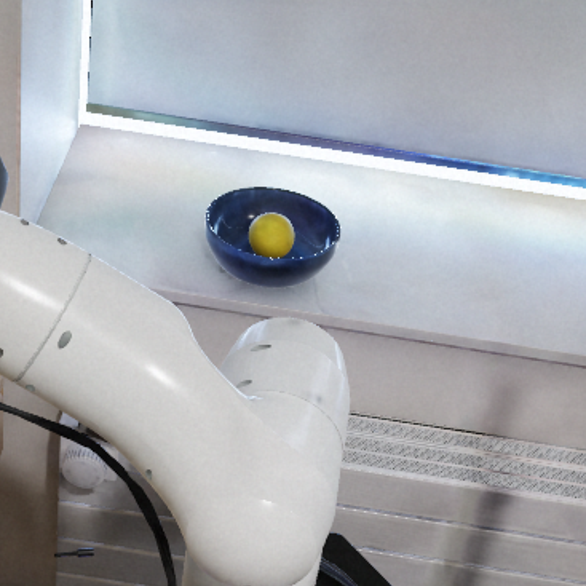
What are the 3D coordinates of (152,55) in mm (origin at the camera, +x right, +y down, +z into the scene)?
(-215, -361, 2040)

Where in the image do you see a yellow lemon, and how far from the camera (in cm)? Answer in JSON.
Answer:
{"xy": [264, 232], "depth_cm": 181.2}

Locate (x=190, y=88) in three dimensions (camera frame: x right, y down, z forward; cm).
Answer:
(-15.8, -31.4, 206.6)

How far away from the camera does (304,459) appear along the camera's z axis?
3.042ft

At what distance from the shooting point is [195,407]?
92.1cm

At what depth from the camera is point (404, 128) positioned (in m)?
2.074

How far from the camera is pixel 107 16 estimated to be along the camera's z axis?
6.599 ft

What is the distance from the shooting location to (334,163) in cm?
213.3

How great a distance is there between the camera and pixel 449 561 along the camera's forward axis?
1.884 m

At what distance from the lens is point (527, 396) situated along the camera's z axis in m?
1.859

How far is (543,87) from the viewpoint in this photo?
2.019m

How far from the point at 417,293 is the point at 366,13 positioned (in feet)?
1.403

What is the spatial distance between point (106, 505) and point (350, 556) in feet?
1.680
